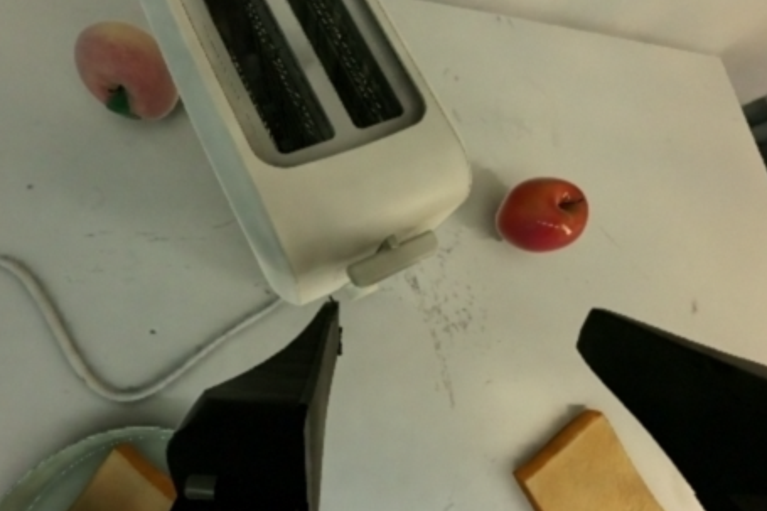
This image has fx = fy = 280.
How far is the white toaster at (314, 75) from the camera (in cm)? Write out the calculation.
Real size ≈ 11.9 cm
Opposite edges: (197, 132), (400, 34)
Apparent size = √((400 - 197)² + (132 - 34)²) = 225 px
Depth = focal length · real size / apparent size = 280 · 11.9 / 225 = 14.8 cm
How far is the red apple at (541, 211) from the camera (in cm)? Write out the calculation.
Real size ≈ 7.5 cm
Opposite edges: (541, 177), (541, 252)
Apparent size = 252 - 177 = 75 px
Depth = focal length · real size / apparent size = 280 · 7.5 / 75 = 28.0 cm
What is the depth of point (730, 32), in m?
0.46
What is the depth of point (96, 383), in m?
0.23
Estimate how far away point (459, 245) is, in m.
0.32
